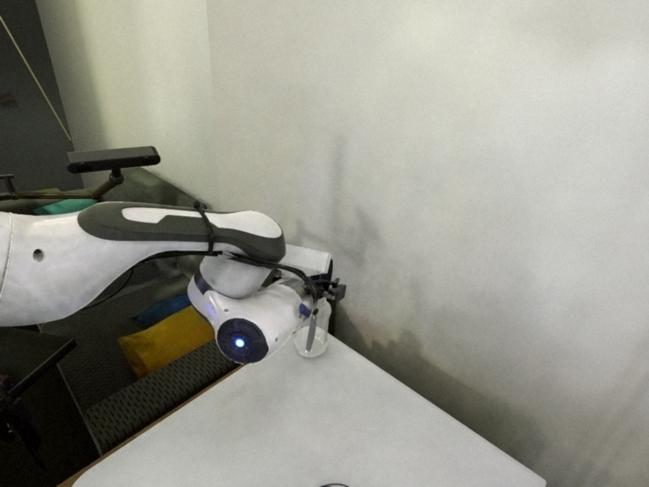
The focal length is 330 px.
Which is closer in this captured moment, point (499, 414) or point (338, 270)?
point (499, 414)

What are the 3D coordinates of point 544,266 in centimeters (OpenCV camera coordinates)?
(46.0, 4.7, 68.4)

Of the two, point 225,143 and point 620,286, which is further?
point 225,143

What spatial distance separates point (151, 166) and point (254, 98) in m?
1.09

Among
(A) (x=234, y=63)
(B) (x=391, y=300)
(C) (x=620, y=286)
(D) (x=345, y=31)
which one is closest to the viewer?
(C) (x=620, y=286)

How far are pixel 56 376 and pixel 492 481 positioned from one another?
1.79m

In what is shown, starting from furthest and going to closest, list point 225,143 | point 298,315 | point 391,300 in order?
1. point 225,143
2. point 391,300
3. point 298,315

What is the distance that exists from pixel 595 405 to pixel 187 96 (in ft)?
5.58

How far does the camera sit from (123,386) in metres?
0.96

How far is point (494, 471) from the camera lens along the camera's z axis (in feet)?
2.00

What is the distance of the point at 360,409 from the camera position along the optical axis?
0.70 metres

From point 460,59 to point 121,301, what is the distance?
1400 mm

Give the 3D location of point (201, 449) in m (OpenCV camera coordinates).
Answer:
(-0.228, 0.381, 0.605)

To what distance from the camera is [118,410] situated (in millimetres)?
729

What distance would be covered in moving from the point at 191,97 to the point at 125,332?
989mm

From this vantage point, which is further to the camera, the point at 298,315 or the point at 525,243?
the point at 525,243

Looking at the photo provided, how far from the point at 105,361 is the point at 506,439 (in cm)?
119.6

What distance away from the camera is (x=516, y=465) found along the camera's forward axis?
2.049 feet

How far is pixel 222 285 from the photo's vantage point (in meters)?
0.46

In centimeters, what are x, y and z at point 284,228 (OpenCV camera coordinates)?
(-15.0, -5.6, 123.6)

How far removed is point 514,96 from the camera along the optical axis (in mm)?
634

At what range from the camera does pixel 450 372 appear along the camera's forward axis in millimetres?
921

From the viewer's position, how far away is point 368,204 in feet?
3.09
